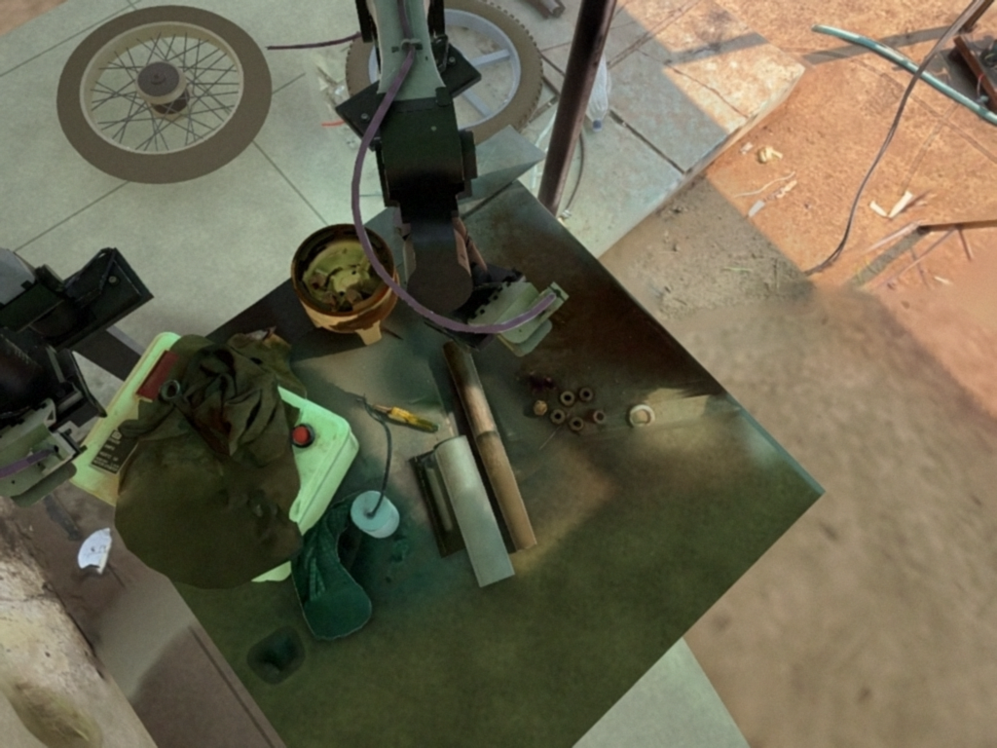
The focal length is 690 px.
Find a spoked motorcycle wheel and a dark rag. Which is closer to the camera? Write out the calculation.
Spoked motorcycle wheel: at (116, 37), depth: about 205.4 cm
Dark rag: at (239, 532), depth: about 79.6 cm
Depths: 79.6 < 205.4
Closer to the camera: dark rag
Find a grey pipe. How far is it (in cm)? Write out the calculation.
Location: (451, 455)
Edge pixels: (447, 439), (497, 580)
Span in pixels = sqrt((497 - 447)^2 + (580 - 439)^2) = 150 px
Real span: about 18.9 cm
Distance from the camera = focal length * real span / span in pixels = 690 * 18.9 / 150 = 86.9 cm
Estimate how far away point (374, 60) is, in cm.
212.0
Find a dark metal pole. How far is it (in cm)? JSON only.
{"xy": [573, 93], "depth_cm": 91.7}
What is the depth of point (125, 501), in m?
0.805
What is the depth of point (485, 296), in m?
0.691
